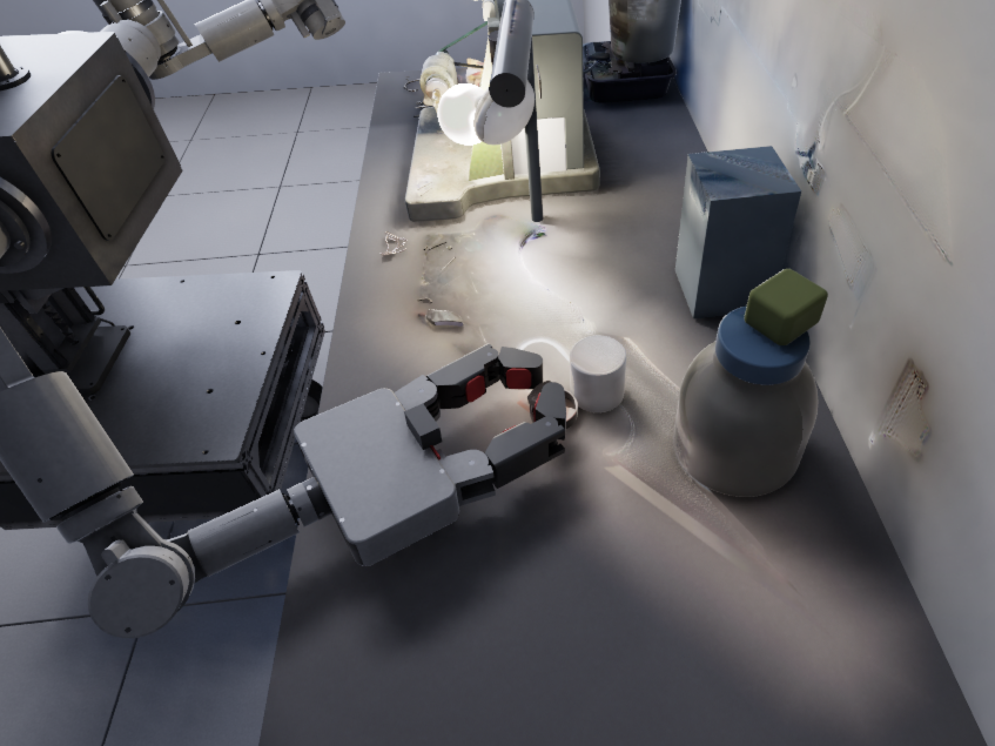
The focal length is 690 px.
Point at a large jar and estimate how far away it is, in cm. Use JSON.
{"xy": [751, 417], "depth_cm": 69.0}
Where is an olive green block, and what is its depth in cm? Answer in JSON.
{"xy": [773, 313], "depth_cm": 65.5}
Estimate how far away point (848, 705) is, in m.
0.626
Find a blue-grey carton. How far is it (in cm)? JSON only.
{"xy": [724, 197], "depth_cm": 83.2}
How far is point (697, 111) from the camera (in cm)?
133.6
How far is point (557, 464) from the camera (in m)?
0.811
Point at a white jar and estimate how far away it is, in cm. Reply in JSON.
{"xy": [606, 363], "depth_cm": 82.1}
